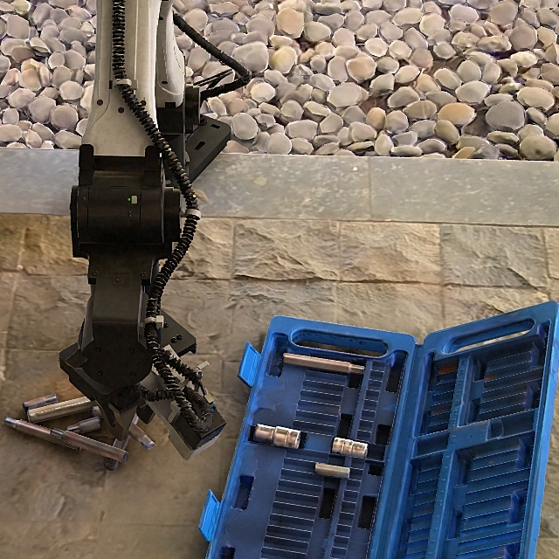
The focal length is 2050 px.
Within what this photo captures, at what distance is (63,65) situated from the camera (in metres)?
2.36

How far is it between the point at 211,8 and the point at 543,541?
953 millimetres

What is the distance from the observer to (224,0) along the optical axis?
2.47 m

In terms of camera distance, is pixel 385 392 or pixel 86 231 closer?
pixel 86 231

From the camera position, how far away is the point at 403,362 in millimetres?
1873

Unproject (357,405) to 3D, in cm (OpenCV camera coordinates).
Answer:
(6.9, 11.2, 181.8)

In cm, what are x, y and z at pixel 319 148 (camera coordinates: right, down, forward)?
(4.4, -14.6, 228.2)

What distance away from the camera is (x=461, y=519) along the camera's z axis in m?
1.69

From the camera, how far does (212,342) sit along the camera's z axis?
1.90 m

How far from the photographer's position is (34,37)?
2390mm

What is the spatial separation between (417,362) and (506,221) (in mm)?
248

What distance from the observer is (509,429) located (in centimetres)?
174.1

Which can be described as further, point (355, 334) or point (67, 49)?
point (67, 49)

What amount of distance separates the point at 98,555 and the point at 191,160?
0.50 metres

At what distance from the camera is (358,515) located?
1733 millimetres

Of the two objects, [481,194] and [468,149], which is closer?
[481,194]

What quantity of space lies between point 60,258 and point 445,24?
2.288ft

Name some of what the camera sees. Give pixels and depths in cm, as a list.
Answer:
- chrome socket adapter (280, 435): 178.1 cm
- pebble (244, 127): 227.4 cm
